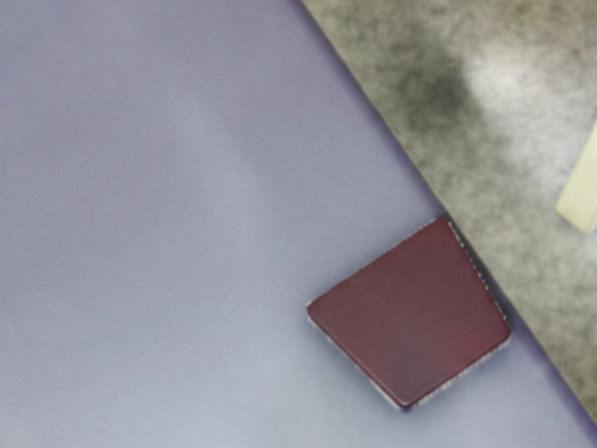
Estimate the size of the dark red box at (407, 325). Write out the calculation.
Physical size ≈ 7.3 cm
Endpoints: (351, 363), (480, 277)
Apparent size = √((480 − 351)² + (363 − 277)²) = 155 px
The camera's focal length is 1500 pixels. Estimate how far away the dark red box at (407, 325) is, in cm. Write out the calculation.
Distance = focal length × physical size / apparent size = 1500 × 7.3 / 155 = 70.6 cm
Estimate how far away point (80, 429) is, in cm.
74.0
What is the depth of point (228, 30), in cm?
77.9
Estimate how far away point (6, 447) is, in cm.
74.3
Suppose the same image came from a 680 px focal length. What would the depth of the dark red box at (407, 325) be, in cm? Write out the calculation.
Distance = focal length × physical size / apparent size = 680 × 7.3 / 155 = 32.0 cm
